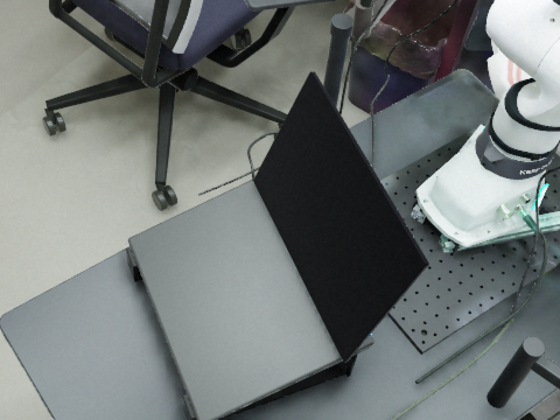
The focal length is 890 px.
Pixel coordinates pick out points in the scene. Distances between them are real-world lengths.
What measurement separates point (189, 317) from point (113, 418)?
0.623ft

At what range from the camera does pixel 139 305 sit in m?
1.45

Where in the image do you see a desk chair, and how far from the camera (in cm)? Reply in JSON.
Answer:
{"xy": [174, 51], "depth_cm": 211.4}

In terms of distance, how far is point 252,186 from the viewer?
4.805 ft

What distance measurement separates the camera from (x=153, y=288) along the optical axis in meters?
1.41

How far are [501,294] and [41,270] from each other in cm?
130.2

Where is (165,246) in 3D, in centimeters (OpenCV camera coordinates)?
(-18.8, 6.0, 144.2)

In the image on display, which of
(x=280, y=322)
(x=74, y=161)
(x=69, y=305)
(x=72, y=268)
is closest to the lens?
(x=280, y=322)

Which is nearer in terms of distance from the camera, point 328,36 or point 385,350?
point 385,350

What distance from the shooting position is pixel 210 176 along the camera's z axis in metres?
2.55

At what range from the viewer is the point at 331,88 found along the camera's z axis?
147.4 cm

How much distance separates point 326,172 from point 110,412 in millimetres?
493

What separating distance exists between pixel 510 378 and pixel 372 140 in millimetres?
548

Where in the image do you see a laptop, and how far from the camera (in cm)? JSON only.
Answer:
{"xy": [261, 249], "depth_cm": 140.7}

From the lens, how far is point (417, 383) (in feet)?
4.59

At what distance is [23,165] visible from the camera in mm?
2525

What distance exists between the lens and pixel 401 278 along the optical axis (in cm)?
115.3

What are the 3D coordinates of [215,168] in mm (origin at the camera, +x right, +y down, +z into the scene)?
(-188, -120, 2570)
